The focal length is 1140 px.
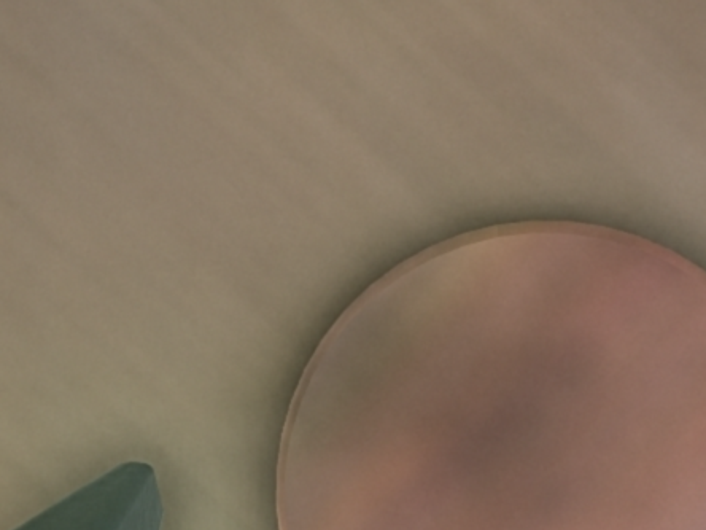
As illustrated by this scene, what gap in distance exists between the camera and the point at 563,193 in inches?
5.16

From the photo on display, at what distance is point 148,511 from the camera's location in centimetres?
12.5

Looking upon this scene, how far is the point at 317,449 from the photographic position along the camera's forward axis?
0.425ft

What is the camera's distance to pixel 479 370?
12.6 cm

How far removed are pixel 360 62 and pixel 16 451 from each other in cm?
6.1

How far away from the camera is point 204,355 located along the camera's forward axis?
13.8 cm

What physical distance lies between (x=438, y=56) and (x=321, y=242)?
2.6cm

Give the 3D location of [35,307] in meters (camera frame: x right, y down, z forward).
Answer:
(-0.037, 0.005, 0.142)

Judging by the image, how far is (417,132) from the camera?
134 millimetres

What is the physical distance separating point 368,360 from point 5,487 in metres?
0.05

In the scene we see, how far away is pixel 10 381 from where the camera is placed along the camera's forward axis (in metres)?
0.14

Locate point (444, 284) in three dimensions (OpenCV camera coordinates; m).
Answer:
(0.010, 0.002, 0.127)

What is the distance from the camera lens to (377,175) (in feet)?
0.44
